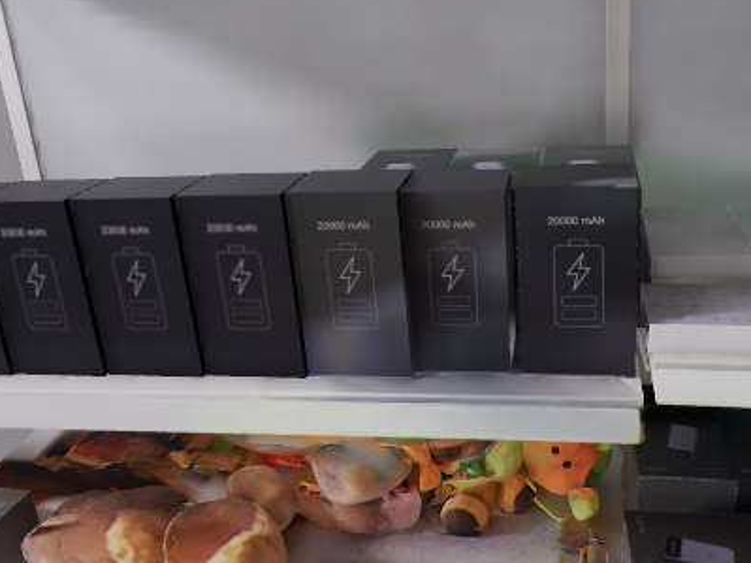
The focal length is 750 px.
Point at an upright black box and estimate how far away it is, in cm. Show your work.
Location: (597, 289)
Endpoints: (575, 163), (575, 376)
Size in the image = 376 − 163 = 213 px
Physical size ≈ 18.6 cm
Depth = focal length × physical size / size in the image = 750 × 18.6 / 213 = 65.5 cm
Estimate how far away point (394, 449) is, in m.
0.918
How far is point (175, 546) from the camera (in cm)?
81.2
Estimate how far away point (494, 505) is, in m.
0.920
